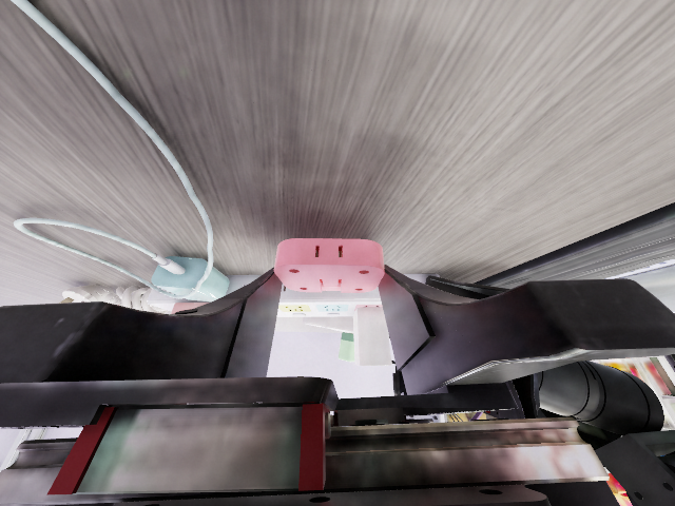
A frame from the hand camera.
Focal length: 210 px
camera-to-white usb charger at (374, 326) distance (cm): 21.5
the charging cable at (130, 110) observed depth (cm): 7.4
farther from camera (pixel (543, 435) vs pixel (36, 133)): pixel (36, 133)
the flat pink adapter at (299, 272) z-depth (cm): 12.3
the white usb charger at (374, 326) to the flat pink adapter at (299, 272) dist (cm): 12.7
